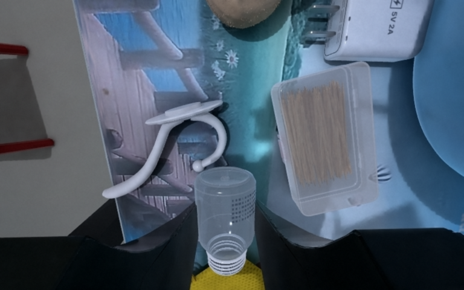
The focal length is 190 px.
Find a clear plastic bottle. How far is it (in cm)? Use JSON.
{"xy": [228, 226], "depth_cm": 11.8}
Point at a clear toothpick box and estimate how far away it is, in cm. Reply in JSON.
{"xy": [335, 125], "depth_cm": 11.7}
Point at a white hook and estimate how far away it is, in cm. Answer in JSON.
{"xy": [122, 188], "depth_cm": 13.9}
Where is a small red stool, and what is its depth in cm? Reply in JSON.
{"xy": [11, 146], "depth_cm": 55.8}
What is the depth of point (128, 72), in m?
0.130
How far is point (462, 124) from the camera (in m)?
0.094
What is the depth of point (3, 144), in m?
0.545
